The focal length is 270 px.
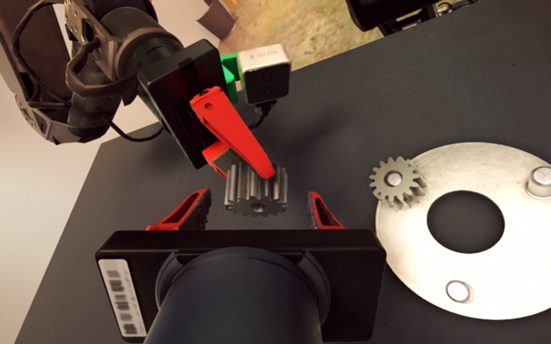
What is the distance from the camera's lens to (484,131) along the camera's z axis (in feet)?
0.763

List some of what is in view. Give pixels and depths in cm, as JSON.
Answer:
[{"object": "silver planetary gear", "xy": [273, 194], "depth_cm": 16.8}]

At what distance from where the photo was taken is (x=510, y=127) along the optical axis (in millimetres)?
221

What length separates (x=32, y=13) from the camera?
0.868 ft

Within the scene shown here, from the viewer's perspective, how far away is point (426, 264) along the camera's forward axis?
0.710ft

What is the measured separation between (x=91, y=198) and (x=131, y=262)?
912 millimetres

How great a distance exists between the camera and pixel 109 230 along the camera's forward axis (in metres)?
0.662

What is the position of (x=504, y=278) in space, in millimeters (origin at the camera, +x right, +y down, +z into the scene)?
(158, 73, 185)

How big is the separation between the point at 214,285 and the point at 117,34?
0.229m

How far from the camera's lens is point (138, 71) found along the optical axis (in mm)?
208

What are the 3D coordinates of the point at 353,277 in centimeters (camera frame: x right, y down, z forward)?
(3.0, 4.1, 10.3)

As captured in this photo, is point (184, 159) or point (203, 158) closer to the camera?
point (203, 158)

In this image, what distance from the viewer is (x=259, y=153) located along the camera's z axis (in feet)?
0.533

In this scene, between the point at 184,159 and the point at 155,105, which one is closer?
the point at 155,105

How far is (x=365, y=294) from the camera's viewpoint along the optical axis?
0.350ft

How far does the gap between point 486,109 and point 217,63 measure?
23.3cm

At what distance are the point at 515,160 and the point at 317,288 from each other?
0.670 feet

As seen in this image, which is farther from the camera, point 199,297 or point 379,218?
point 379,218
